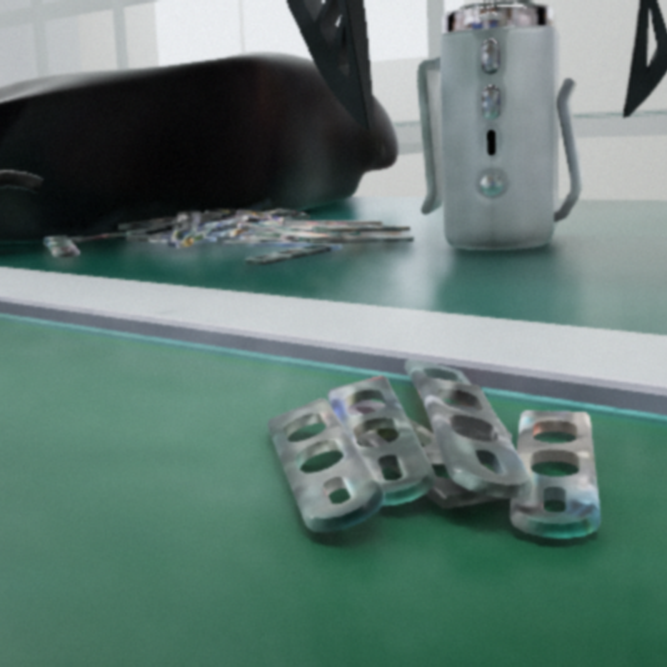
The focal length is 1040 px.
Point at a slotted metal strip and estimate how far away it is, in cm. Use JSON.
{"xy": [324, 511], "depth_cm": 12.3}
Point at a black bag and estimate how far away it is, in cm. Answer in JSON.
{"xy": [212, 115], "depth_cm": 47.0}
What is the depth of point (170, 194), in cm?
45.9
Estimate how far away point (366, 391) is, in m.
0.166
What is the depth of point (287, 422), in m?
0.159
